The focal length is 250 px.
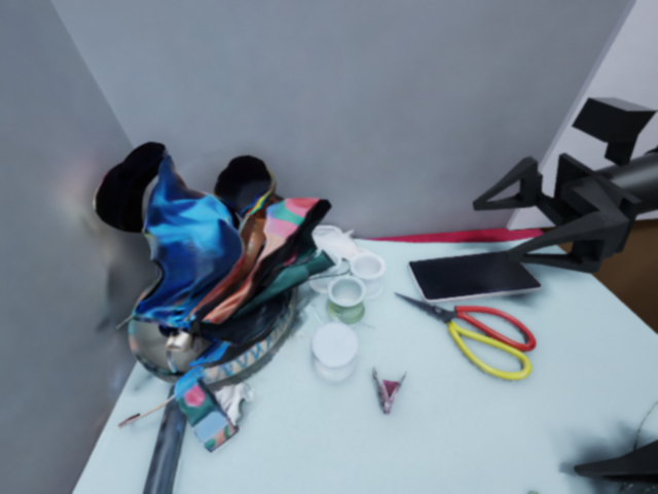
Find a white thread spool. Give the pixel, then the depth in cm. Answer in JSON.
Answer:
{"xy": [333, 367], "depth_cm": 25.4}

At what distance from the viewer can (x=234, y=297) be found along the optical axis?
0.227 meters

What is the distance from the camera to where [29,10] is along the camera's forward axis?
0.213 metres

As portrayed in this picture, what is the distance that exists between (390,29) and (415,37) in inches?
1.17

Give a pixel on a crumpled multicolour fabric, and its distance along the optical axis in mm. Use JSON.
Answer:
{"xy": [197, 261], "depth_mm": 230}

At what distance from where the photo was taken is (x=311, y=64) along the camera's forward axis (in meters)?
0.277

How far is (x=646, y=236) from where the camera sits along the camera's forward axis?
0.505m

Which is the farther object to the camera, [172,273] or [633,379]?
[633,379]

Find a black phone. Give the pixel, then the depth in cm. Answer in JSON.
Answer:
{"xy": [488, 272], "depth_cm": 36.6}

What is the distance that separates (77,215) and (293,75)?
0.262 m

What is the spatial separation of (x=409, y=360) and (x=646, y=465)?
171 mm

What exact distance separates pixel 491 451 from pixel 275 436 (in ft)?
0.651

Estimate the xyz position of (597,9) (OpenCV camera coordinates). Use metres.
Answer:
(0.280, -0.247, 0.262)

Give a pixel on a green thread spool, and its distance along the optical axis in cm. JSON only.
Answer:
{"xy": [346, 288], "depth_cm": 33.8}

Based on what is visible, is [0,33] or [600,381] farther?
[600,381]

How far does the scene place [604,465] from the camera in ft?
0.611

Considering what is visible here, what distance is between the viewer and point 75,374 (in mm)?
227

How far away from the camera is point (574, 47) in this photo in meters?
0.282

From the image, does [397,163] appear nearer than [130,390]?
No

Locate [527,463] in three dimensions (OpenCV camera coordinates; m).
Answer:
(0.173, 0.188, 0.219)

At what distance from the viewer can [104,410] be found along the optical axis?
253 mm
